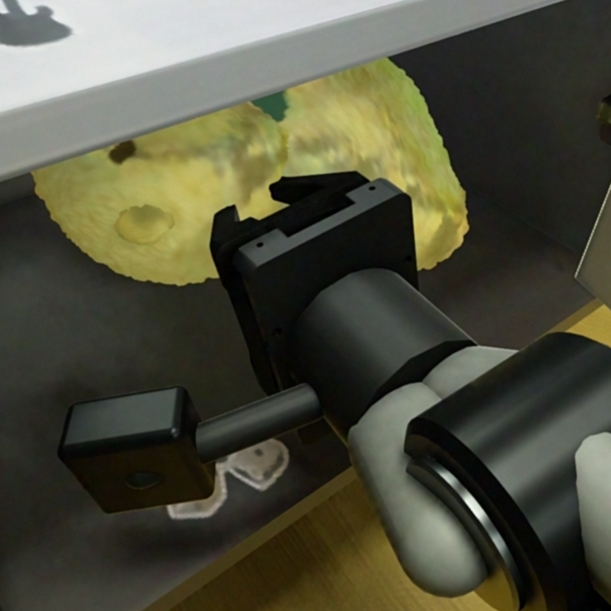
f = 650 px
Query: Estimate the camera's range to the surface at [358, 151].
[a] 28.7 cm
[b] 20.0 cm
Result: [a] 28.7 cm
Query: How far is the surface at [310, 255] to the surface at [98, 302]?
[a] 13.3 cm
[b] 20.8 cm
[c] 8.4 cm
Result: [b] 20.8 cm
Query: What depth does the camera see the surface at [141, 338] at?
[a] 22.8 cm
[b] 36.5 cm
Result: [b] 36.5 cm
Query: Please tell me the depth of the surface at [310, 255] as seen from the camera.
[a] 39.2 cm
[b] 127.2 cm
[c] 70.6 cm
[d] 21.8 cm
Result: [d] 21.8 cm
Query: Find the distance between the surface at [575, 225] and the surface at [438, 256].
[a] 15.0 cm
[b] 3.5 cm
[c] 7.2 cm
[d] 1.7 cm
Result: [a] 15.0 cm
